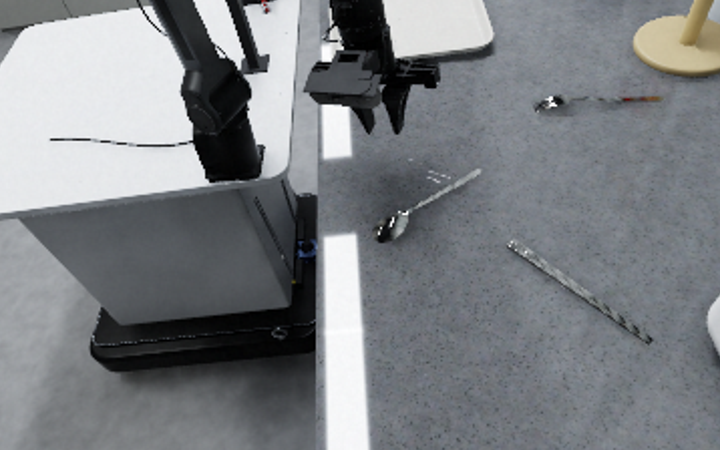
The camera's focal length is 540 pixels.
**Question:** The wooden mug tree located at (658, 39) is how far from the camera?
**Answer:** About 0.88m.

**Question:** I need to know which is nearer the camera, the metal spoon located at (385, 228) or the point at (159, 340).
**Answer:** Going with the metal spoon located at (385, 228).

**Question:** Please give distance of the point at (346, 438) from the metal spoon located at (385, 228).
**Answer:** About 0.27m, straight-line.

